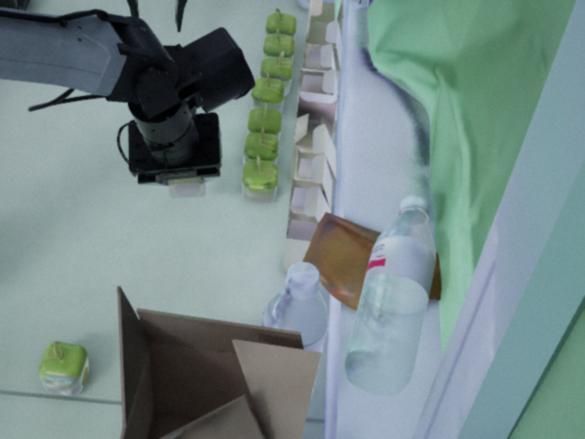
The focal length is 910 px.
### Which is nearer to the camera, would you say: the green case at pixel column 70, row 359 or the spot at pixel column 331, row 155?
The closer one is the green case at pixel column 70, row 359.

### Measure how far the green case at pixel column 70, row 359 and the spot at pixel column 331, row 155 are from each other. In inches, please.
Straight line: 15.9 in.

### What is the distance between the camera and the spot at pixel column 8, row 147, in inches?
That's 48.3 in.

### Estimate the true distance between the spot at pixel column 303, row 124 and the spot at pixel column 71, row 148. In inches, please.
Looks like 12.5 in.

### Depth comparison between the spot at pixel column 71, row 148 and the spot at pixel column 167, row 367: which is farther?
I'd go with the spot at pixel column 71, row 148.

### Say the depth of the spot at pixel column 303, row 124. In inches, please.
About 46.7 in.

